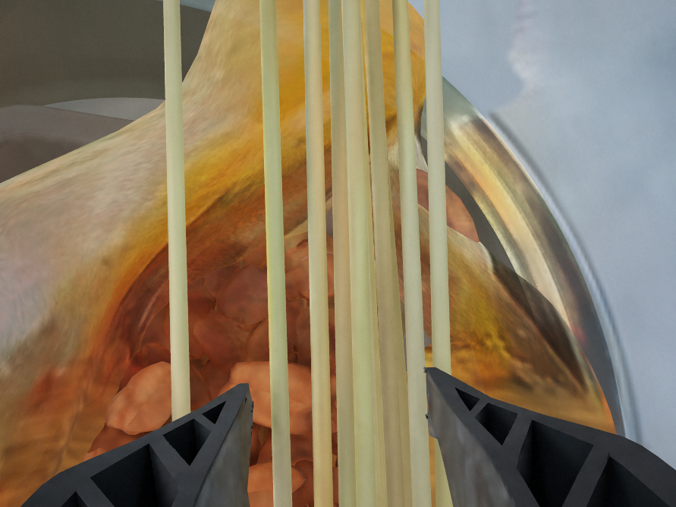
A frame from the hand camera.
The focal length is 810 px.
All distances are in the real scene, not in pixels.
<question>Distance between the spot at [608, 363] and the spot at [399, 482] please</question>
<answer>roughly 16.6 cm</answer>
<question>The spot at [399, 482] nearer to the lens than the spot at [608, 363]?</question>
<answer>yep</answer>
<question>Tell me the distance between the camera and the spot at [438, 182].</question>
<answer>Depth: 13.7 cm.</answer>
